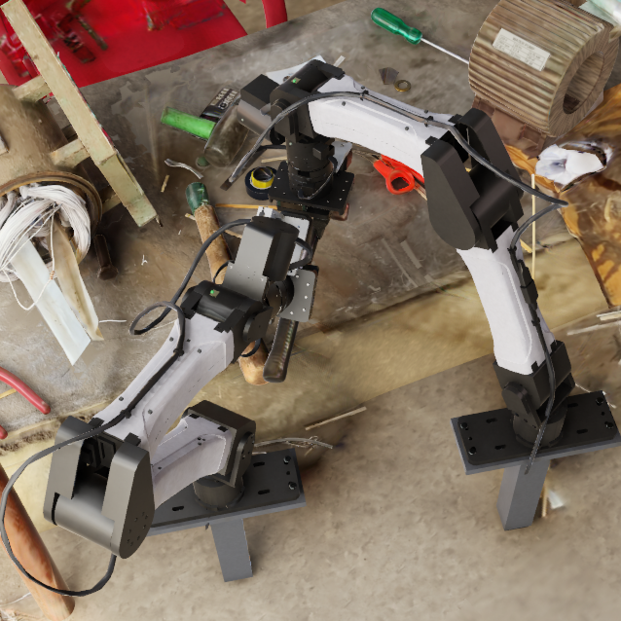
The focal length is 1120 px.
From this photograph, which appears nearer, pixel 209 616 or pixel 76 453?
pixel 76 453

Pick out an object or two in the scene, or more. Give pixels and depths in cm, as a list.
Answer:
- crumpled white paper (574, 164): 170.6 cm
- wooden club (201, 206): 168.1 cm
- green handled mallet (219, 143): 174.7 cm
- red handled pliers (27, 391): 152.3 cm
- small hammer (280, 362): 145.7 cm

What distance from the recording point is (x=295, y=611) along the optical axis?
1605 mm

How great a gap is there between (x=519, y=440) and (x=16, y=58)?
4.437 feet

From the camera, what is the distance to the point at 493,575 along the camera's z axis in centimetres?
163.6

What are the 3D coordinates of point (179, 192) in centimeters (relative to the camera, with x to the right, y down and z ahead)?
(-20.4, -18.5, 175.4)

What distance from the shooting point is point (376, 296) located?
5.331 feet

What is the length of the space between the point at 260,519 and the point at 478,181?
0.697 m

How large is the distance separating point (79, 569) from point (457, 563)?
21.85 inches

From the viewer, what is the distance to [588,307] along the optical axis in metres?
1.885

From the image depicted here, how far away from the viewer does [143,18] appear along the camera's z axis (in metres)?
2.492

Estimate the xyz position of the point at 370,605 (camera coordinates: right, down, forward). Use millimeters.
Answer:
(86, 423, 1610)

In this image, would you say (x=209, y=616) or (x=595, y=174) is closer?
(x=209, y=616)

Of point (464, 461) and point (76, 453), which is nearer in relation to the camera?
point (76, 453)

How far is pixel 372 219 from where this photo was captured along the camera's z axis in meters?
1.706

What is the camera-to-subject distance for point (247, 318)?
120.8 cm

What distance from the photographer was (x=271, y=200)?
4.800ft

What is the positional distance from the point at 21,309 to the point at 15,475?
24.58 inches
